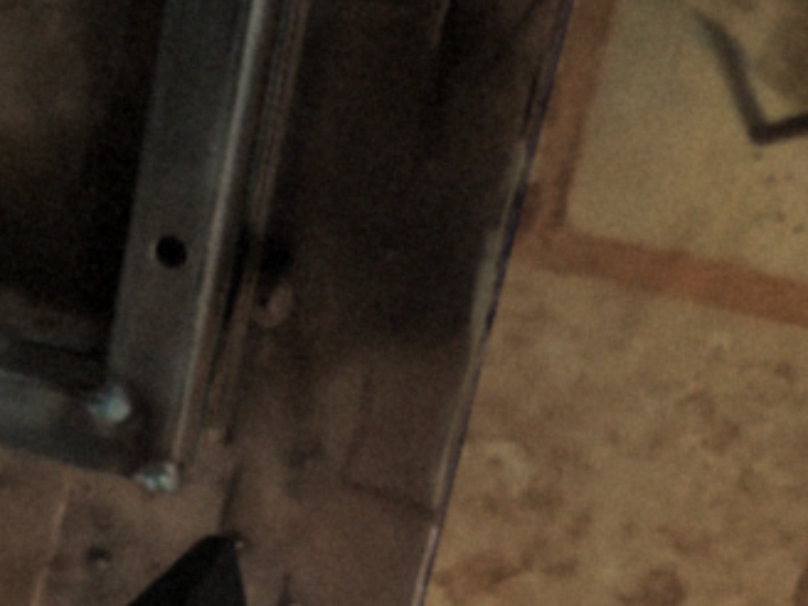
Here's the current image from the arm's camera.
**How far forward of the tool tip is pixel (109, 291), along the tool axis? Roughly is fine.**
That'd be 10 centimeters.

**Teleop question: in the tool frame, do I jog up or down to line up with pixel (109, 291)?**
It's down.

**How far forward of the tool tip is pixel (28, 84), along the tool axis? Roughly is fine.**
That'd be 11 centimeters.

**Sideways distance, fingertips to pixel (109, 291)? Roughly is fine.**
9 centimeters left.

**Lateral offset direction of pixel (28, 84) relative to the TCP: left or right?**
That's left.

